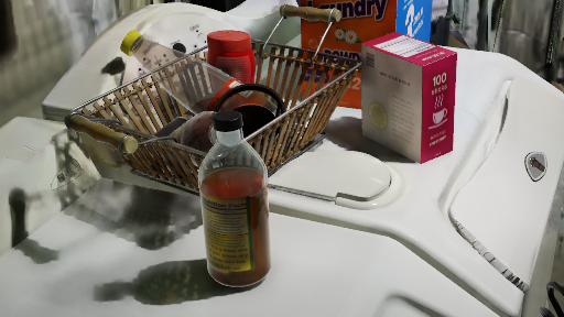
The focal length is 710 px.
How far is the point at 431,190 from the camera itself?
0.924 meters

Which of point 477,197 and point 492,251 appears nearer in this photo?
point 492,251

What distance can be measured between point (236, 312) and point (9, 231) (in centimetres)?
31.0

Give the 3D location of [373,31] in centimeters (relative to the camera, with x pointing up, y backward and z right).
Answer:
(19.3, -107.8, 13.9)

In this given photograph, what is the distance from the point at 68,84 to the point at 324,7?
0.399 meters

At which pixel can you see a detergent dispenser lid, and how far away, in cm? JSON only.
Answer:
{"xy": [338, 170], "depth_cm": 94.6}

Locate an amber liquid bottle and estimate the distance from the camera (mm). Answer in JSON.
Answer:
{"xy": [232, 216], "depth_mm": 709}

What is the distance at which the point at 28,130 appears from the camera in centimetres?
95.9

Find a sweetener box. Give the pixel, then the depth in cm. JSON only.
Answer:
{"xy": [409, 76], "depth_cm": 94.4}

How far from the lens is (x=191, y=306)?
73.3 cm

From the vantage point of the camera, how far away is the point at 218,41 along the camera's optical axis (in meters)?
1.006

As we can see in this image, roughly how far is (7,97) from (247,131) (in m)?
0.588

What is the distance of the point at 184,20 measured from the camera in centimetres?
119.1

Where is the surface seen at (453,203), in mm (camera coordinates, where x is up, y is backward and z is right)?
(-58, -923, 222)

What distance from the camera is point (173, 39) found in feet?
3.796

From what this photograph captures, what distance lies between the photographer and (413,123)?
96.6 centimetres

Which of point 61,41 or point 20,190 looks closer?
point 20,190

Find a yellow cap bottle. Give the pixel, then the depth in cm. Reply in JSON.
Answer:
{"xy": [183, 70], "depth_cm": 97.9}

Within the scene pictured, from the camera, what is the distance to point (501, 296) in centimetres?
83.3

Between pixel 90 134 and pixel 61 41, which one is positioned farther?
pixel 61 41

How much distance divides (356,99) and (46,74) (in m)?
0.641

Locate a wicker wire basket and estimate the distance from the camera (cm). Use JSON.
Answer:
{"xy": [313, 129], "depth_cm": 98.8}
